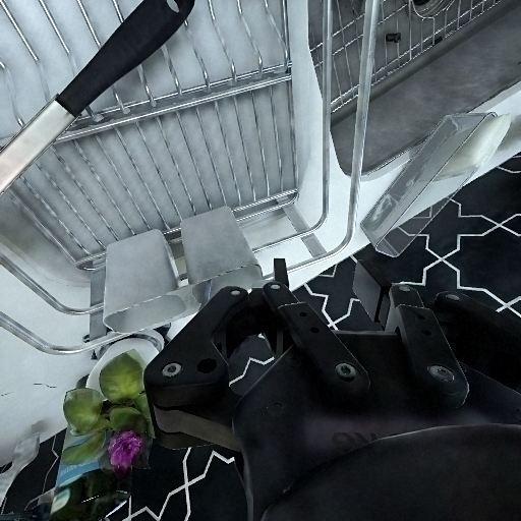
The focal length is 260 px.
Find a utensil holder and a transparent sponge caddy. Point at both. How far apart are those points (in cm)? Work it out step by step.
Utensil holder: at (210, 234), depth ≈ 27.5 cm
Transparent sponge caddy: at (389, 216), depth ≈ 41.2 cm
Offset in the image plane ≈ 26.3 cm
Depth offset = 41.2 − 27.5 = 13.7 cm
Distance = √(offset in the image plane² + depth offset²) = √(26.3² + 13.7²) = 29.7 cm
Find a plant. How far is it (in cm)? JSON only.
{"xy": [105, 400], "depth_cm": 34.0}
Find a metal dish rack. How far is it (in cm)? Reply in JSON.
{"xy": [315, 251], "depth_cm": 30.4}
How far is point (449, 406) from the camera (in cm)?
6.4
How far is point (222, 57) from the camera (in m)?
0.251
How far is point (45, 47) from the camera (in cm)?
20.8
